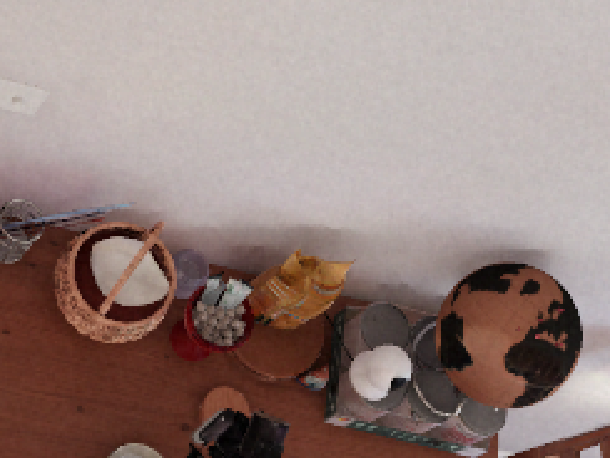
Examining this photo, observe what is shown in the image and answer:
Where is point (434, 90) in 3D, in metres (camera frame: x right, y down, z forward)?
(0.186, -0.198, 2.646)

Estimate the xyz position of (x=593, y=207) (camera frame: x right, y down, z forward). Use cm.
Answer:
(46.5, -3.4, 296.5)

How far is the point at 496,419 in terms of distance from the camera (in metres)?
3.279

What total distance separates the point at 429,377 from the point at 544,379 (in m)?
0.270

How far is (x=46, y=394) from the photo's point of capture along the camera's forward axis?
3061 mm

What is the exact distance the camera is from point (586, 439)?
3.390 metres

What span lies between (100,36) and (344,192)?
0.577 metres

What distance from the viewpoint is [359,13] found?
2.466 metres

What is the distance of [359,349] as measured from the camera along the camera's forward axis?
10.650ft

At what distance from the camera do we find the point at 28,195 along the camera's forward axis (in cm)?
307.6

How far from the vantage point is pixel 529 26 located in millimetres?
2464

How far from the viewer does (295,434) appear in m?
3.229

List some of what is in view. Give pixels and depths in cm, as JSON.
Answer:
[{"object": "golden-brown bag", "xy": [319, 285], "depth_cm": 309.6}, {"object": "red glass footed bowl", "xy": [183, 332], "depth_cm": 319.1}, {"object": "brown globe", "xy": [521, 319], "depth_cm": 301.8}, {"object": "wire caddy", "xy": [1, 250], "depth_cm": 311.4}]
